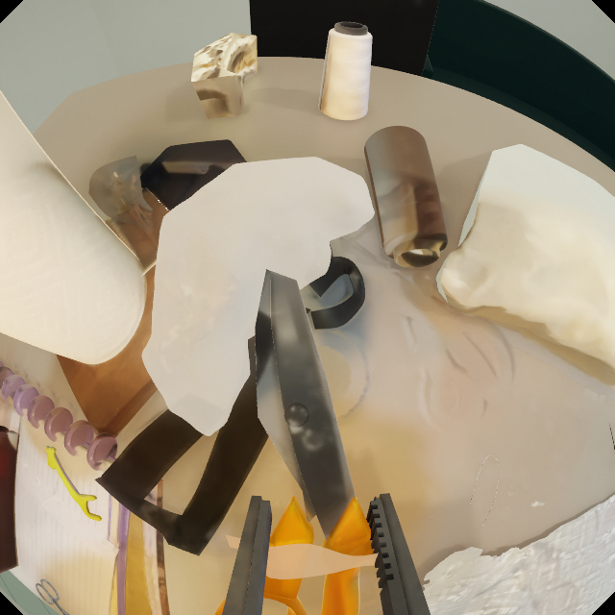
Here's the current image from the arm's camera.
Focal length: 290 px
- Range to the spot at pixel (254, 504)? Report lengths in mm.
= 81
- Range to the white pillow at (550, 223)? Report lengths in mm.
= 144
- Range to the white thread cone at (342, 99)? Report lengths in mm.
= 246
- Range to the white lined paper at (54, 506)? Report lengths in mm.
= 128
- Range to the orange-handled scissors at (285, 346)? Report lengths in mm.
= 101
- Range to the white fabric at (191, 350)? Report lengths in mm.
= 154
